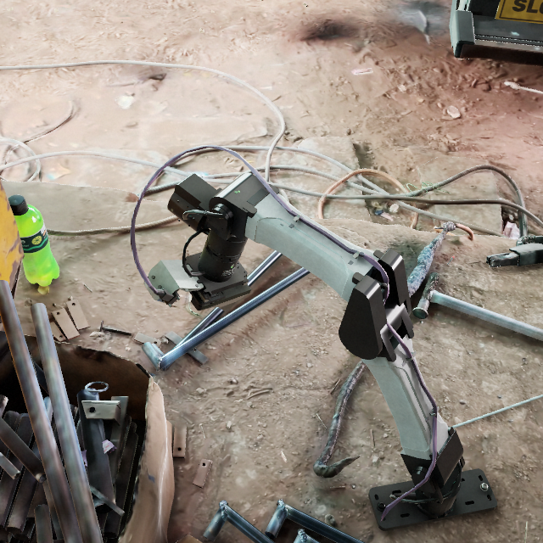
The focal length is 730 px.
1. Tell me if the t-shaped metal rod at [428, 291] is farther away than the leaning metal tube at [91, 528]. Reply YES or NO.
YES.
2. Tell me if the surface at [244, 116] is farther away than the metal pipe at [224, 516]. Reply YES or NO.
YES.
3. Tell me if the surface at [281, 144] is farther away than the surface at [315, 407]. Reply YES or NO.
YES.
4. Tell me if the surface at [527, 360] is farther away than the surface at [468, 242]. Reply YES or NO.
NO.
